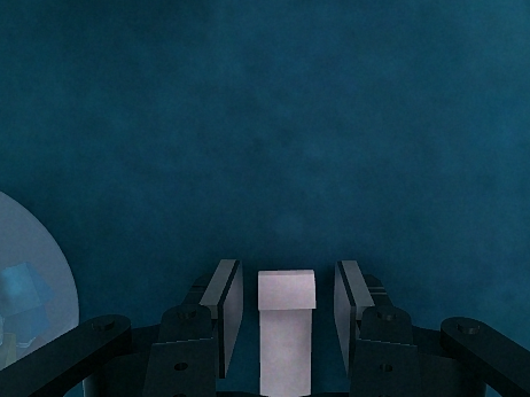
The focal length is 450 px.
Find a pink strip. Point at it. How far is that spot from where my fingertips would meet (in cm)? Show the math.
Where the fingertips would meet: pixel (288, 293), depth ≈ 15.2 cm
Pink strip: pixel (280, 360), depth ≈ 16.6 cm
Ahead = object depth − fingertip depth = 16.6 − 15.2 = 1.4 cm
Right of the fingertips ≈ -0.3 cm
Down from the fingertips ≈ 2.8 cm
Distance = √(ahead² + right² + down²) = √(1.4² + (-0.3)² + 2.8²) = 3.1 cm
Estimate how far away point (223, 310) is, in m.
0.12
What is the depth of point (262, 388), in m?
0.17
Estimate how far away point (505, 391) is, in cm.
8.8
